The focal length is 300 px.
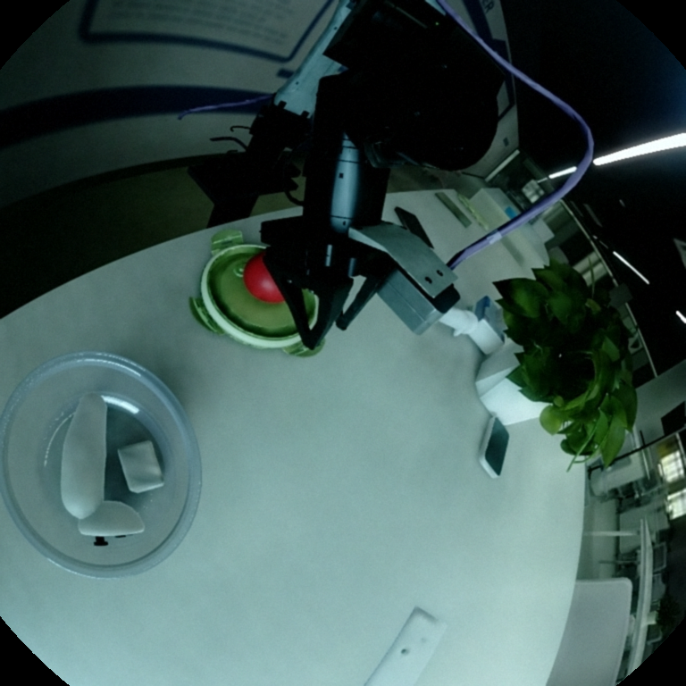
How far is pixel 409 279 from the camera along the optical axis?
165 mm

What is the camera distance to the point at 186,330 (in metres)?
0.301

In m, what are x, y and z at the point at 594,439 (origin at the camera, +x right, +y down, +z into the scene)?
(0.404, 0.156, 0.350)

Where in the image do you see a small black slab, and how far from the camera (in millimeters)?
(491,448), 477 millimeters

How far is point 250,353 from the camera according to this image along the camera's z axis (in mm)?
334

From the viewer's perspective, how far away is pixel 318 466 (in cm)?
31.1

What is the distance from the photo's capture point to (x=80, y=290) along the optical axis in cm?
24.1

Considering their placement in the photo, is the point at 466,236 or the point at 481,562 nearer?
the point at 481,562

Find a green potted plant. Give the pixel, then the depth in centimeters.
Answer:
(506, 383), 50.5 centimeters

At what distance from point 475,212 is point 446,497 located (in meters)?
1.429

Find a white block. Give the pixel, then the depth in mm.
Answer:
(138, 476), 170 mm

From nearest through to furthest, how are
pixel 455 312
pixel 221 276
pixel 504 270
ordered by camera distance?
pixel 221 276 < pixel 455 312 < pixel 504 270

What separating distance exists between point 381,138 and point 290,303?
15.1 cm

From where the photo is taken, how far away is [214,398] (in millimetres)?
285

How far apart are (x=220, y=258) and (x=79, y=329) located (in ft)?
0.653

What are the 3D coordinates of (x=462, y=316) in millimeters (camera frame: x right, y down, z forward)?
(235, -52, 563)

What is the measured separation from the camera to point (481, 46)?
7.5 centimetres

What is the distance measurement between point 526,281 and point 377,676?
1.782 ft

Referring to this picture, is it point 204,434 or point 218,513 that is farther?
point 204,434

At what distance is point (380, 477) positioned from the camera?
0.346 metres
